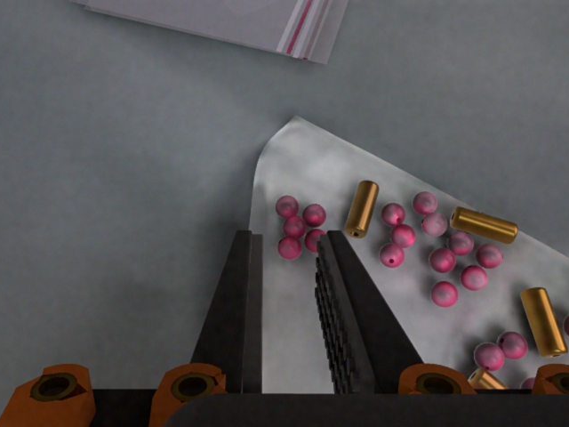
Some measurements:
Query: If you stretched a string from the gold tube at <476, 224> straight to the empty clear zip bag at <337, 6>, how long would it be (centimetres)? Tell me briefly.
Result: About 11.3 centimetres.
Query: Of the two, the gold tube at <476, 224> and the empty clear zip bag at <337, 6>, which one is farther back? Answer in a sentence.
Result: The empty clear zip bag is farther.
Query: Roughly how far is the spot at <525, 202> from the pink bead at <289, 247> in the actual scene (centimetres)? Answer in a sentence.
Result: I get 8.7 centimetres.
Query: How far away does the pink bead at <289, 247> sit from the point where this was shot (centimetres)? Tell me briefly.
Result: Depth: 14.8 centimetres.
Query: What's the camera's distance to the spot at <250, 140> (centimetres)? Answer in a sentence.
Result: That's 17.9 centimetres.
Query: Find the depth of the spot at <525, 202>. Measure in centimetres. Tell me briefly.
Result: Estimated at 17.1 centimetres.
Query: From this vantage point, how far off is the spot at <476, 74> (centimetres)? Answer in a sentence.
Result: The depth is 19.9 centimetres.
